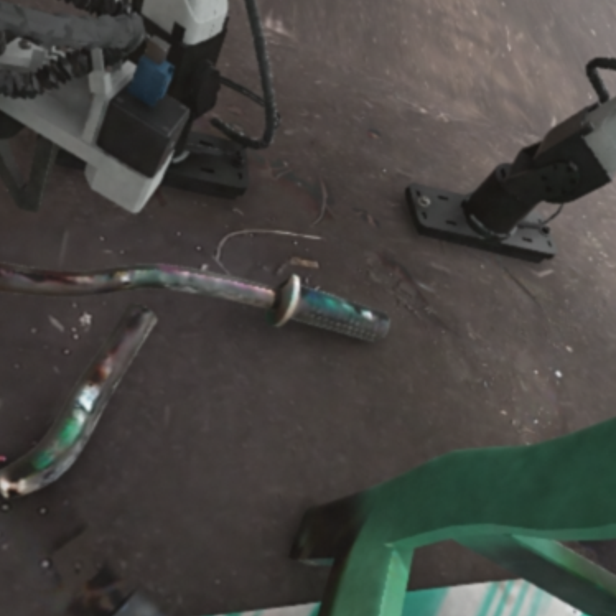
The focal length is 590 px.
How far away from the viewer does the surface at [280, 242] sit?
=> 60.7 cm
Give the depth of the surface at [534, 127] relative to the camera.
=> 101.4 cm
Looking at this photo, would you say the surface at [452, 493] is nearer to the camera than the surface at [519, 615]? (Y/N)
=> Y
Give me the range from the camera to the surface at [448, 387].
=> 58.8 cm
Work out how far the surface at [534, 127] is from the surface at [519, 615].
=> 76.8 cm
